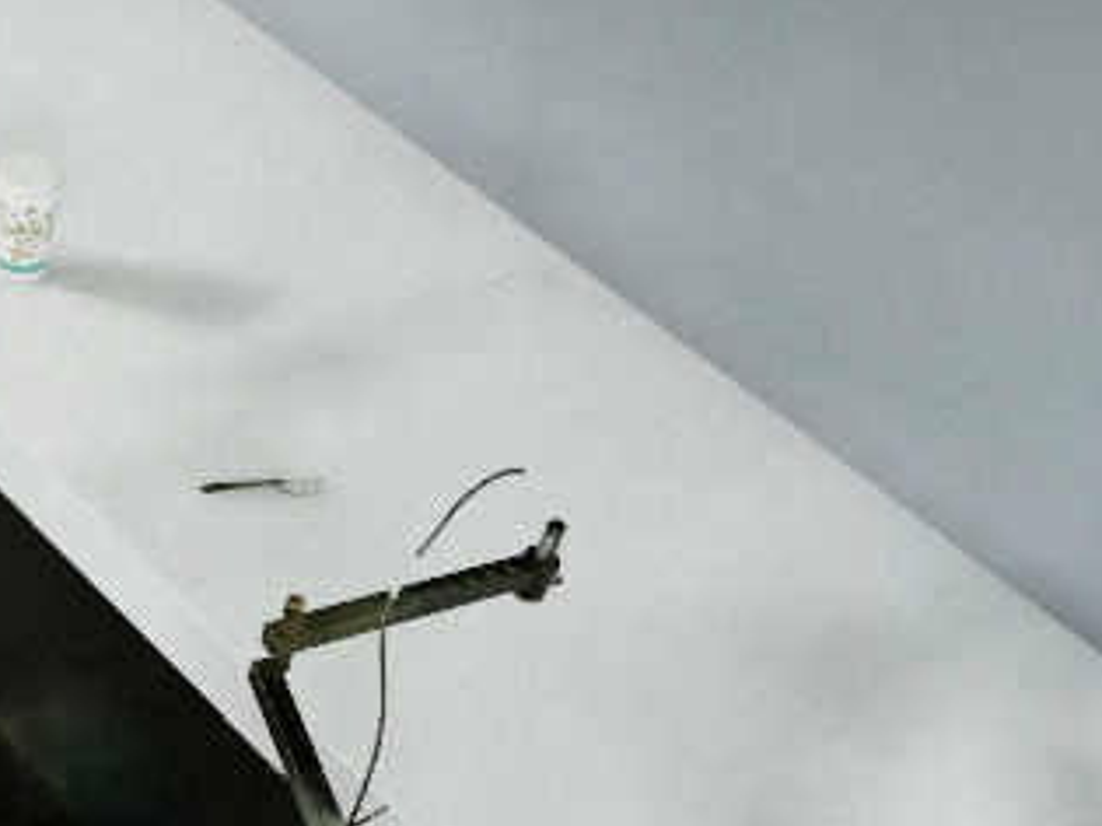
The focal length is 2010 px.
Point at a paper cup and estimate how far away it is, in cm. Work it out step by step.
Location: (19, 232)
Endpoints: (26, 154), (26, 280)
Size in the image = 280 - 154 = 126 px
True size ≈ 13.5 cm
Distance = focal length × true size / size in the image = 2010 × 13.5 / 126 = 215.4 cm
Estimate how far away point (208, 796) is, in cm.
311.0
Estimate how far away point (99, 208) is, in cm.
233.9
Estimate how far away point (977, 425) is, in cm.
207.1
